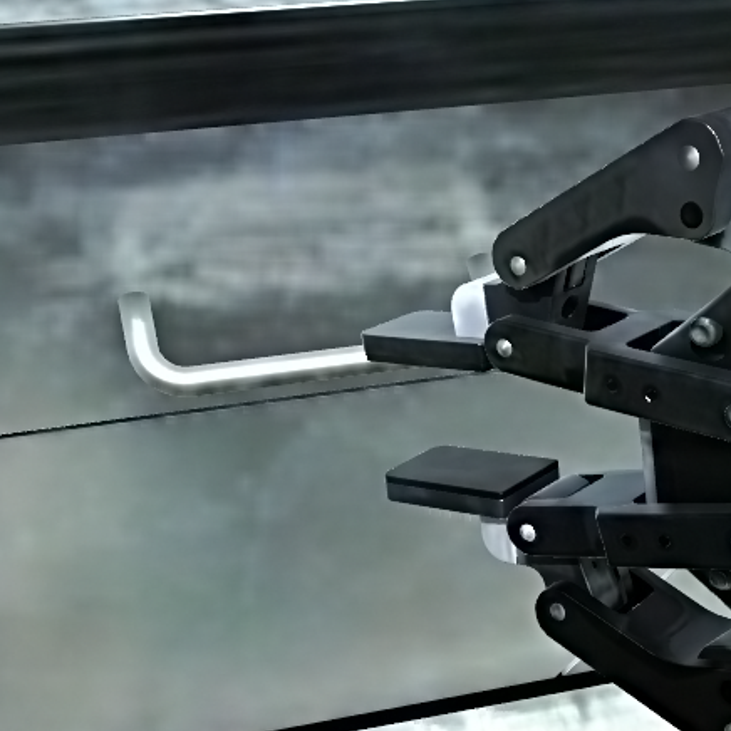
So how far away from us is the spot at pixel (x=334, y=141) in this picture (cm)? Leave out the unit.

34

Which one is farther, camera-wise: the spot at pixel (x=726, y=200) or the spot at pixel (x=458, y=411)?

spot at pixel (x=458, y=411)

How far do you reckon the spot at pixel (x=594, y=527) is from the spot at pixel (x=713, y=654) (cm)? Leave out the unit.

4

